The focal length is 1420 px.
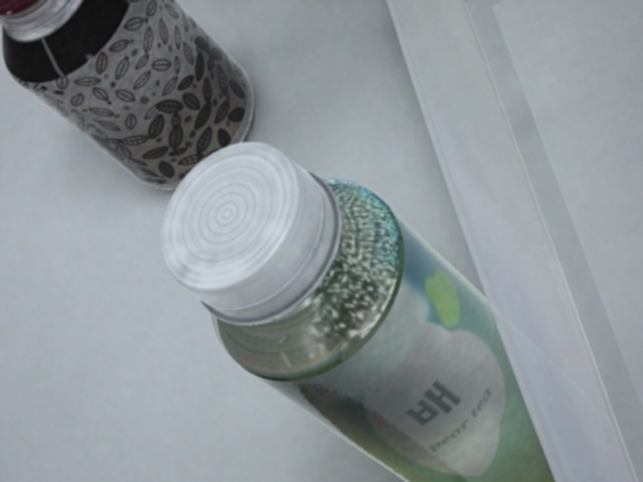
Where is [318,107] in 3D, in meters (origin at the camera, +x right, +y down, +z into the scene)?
(-0.001, -0.055, 0.589)

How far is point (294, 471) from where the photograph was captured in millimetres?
514

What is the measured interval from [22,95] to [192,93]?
0.157m

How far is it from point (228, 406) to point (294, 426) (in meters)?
0.032

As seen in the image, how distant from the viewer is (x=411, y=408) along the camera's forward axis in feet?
1.211

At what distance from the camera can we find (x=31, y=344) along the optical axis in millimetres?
612

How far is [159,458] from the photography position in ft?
1.798

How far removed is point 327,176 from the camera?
0.570 metres

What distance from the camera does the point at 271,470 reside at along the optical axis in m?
0.519

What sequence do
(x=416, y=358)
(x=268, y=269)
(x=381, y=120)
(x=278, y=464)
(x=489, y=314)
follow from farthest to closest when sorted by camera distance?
(x=381, y=120) > (x=278, y=464) > (x=489, y=314) > (x=416, y=358) > (x=268, y=269)

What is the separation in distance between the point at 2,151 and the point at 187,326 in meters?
0.166

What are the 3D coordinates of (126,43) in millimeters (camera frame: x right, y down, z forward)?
(-73, -74, 536)

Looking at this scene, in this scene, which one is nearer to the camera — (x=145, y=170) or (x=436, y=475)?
(x=436, y=475)

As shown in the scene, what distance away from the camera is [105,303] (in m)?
0.600

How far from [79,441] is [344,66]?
0.617 feet

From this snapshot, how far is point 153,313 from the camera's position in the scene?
58.4 centimetres

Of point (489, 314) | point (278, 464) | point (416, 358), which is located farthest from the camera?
point (278, 464)

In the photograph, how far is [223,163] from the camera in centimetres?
34.1

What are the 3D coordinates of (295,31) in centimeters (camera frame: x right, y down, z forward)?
(-1.1, -9.1, 61.7)

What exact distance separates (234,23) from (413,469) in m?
0.296

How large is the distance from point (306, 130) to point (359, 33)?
0.158 feet

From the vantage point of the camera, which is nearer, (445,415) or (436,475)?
(445,415)
